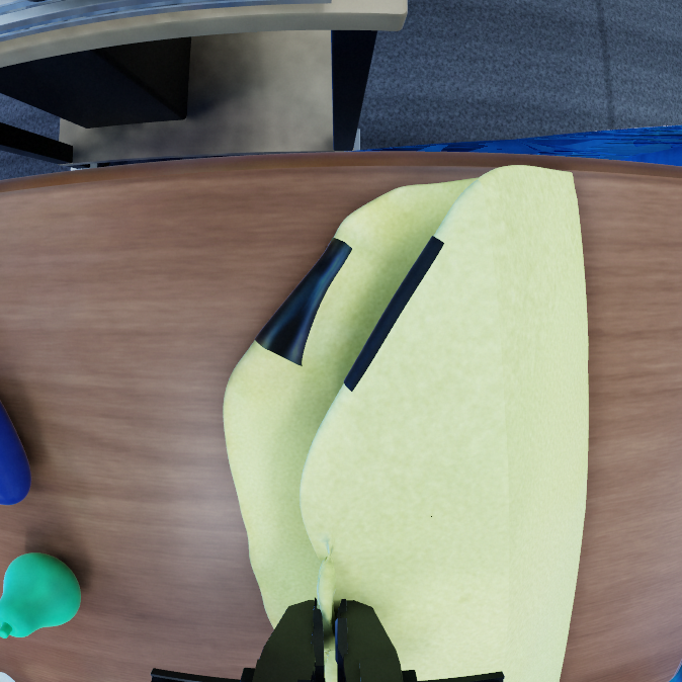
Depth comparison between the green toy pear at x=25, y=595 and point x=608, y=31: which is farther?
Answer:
point x=608, y=31
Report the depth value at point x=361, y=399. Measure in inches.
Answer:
5.6 inches
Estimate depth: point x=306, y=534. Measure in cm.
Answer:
20.9 centimeters
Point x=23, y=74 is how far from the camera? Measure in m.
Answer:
0.373 meters
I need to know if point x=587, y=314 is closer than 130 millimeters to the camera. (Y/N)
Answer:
N
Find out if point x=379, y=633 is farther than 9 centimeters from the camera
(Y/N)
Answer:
Y
